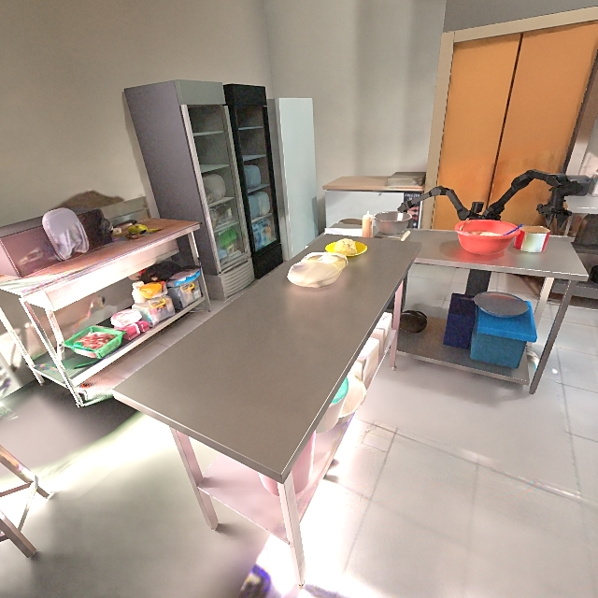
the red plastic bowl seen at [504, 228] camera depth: 190 cm
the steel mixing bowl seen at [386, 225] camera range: 203 cm
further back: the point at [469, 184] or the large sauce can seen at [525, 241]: The point at [469, 184]
